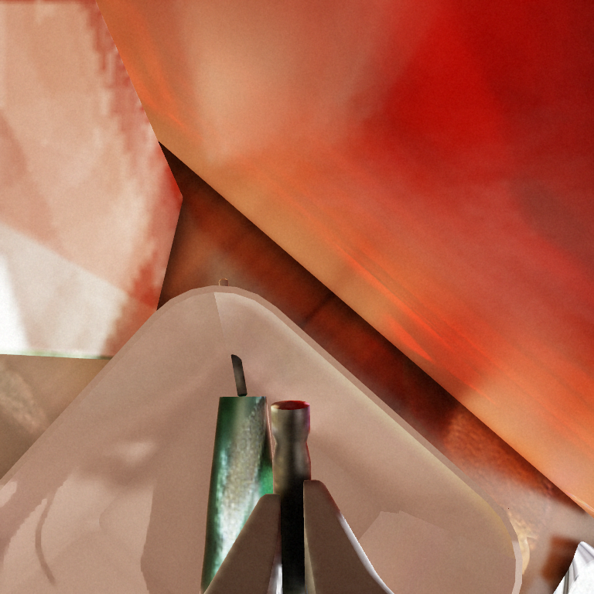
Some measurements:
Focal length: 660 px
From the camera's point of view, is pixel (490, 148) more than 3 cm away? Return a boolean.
true

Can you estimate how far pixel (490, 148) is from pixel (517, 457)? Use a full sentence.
Measured point to point, pixel (517, 457) and pixel (490, 148) are 16.0 cm apart.

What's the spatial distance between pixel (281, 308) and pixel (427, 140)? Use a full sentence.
The distance from pixel (281, 308) to pixel (427, 140) is 13.3 cm.

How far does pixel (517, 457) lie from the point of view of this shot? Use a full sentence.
The camera is separated from pixel (517, 457) by 20.6 cm.

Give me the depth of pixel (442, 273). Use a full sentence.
The photo places pixel (442, 273) at a depth of 11.4 cm.

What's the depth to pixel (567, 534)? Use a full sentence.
The photo places pixel (567, 534) at a depth of 20.5 cm.

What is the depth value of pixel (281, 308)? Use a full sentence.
The range from the camera to pixel (281, 308) is 20.7 cm.

